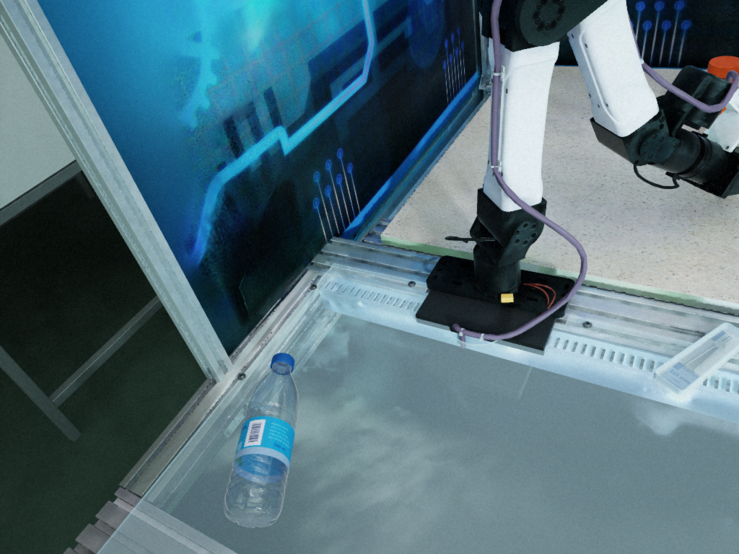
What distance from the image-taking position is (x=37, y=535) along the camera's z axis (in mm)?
1519

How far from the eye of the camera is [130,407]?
180.2cm

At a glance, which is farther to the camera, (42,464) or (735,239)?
(42,464)

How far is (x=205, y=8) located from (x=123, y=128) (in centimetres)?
17.8

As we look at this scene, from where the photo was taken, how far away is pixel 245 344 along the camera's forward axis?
33.11 inches

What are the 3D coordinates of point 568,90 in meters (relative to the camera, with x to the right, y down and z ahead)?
(0.436, -0.409, 1.234)

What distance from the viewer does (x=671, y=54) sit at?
1.22m

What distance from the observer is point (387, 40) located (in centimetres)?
100.5

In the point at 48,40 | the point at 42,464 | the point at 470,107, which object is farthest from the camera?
the point at 42,464

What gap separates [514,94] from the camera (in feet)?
1.97

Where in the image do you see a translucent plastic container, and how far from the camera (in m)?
(679, 371), 0.639 m

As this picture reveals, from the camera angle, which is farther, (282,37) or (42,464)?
(42,464)

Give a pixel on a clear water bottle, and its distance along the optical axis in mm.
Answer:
(255, 443), 617 mm

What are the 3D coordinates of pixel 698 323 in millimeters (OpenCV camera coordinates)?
(413, 58, 707)

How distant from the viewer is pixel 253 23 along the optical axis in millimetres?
717

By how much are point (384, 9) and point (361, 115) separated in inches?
7.39

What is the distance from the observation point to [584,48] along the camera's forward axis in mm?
609

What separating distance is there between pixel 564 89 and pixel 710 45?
0.30m

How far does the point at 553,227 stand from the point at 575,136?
1.764 feet
